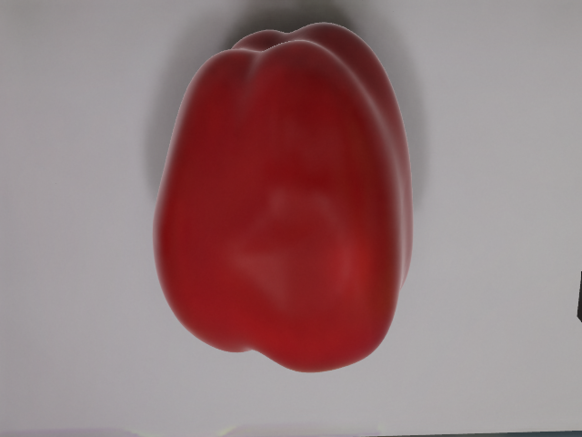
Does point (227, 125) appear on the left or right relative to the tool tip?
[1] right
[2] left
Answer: 2
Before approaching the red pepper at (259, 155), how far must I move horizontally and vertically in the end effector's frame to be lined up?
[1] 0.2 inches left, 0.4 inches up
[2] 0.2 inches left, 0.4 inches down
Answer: 2
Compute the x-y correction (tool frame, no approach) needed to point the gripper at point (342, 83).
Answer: 0.6 inches right, 0.2 inches up
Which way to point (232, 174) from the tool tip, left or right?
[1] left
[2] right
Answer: 1
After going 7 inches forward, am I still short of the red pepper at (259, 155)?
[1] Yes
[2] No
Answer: 2
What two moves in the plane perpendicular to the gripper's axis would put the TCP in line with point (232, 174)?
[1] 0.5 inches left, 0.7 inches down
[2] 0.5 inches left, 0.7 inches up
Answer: 1
